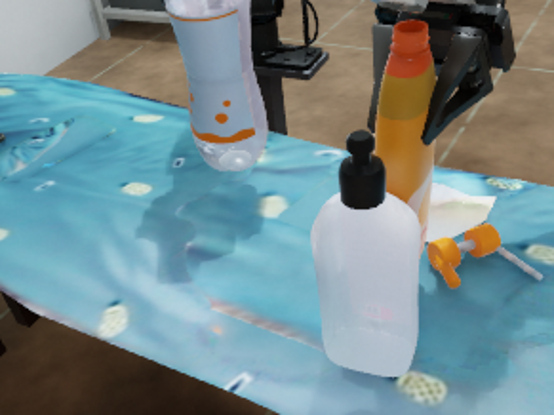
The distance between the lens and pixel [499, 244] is 64 centimetres.
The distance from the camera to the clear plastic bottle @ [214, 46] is 64 centimetres.
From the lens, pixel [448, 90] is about 47 centimetres away.
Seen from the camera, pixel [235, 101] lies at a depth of 68 centimetres.
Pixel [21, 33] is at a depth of 213 centimetres.
